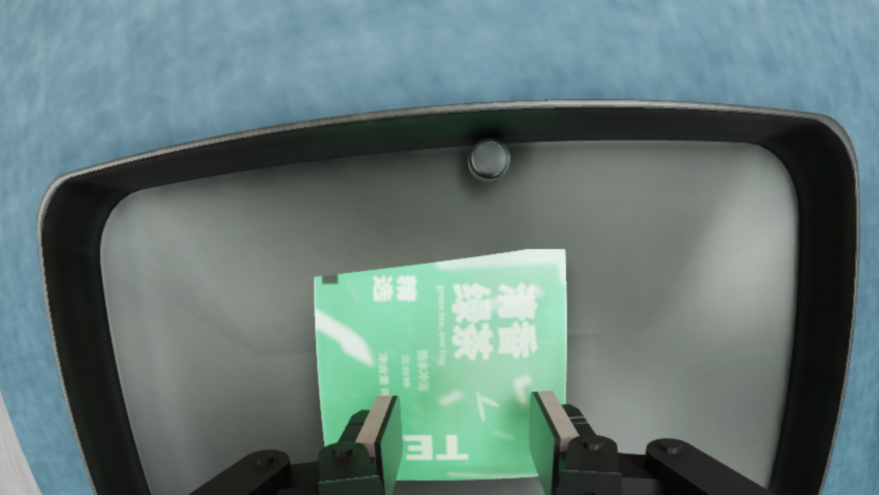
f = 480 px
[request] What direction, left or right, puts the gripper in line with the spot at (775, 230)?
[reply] Right.
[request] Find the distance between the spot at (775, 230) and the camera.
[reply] Approx. 6.1 inches.
